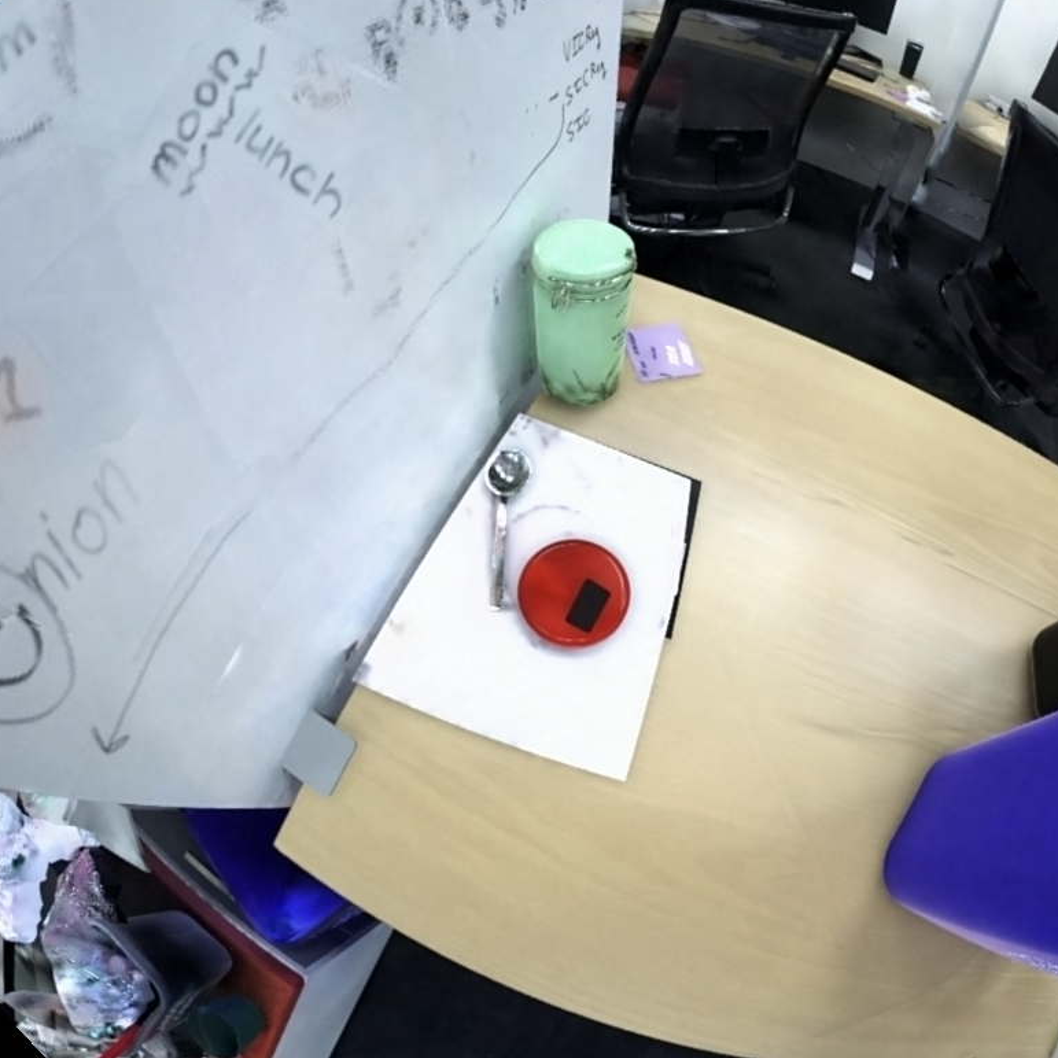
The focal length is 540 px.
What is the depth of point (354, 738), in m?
0.38
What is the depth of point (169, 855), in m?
0.47
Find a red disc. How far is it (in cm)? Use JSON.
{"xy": [570, 590], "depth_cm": 42.9}
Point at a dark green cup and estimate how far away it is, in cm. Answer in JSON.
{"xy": [250, 1003], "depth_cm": 33.8}
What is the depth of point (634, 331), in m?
0.60
